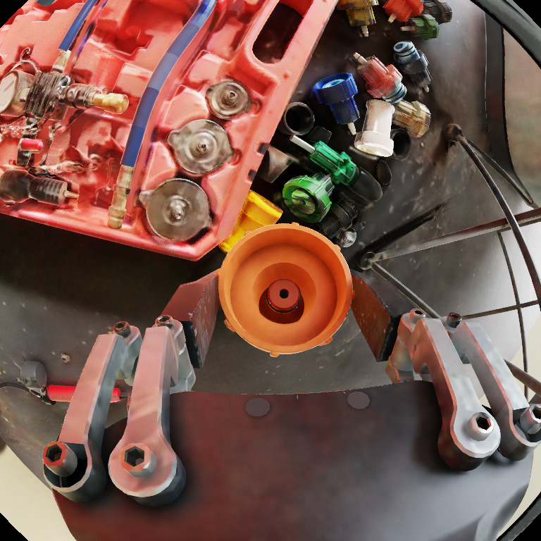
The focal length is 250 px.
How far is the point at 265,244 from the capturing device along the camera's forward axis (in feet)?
0.43

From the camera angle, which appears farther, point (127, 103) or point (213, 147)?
point (213, 147)

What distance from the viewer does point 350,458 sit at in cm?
3.1

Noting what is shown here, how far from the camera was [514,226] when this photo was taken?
0.619 ft

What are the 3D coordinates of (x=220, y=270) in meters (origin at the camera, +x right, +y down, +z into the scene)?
(-0.023, 0.000, 0.112)

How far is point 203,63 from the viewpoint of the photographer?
0.18 metres

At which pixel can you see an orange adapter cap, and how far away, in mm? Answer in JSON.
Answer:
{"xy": [258, 284], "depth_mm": 134}

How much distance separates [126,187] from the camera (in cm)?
18.7

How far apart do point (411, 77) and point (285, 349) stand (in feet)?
1.40

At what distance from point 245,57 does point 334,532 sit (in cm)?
29.5

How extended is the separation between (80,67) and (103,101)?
0.08m

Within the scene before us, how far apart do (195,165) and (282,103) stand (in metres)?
0.11

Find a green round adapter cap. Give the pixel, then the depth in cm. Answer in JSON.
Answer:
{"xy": [299, 192], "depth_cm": 28.0}

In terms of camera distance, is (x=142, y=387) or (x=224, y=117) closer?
(x=142, y=387)

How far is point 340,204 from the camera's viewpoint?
0.32m

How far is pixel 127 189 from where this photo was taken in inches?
7.41

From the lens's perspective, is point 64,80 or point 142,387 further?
point 64,80

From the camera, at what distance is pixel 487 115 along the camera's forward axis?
29.4 centimetres

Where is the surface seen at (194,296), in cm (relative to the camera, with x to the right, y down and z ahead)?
(-2.7, 0.9, 8.7)
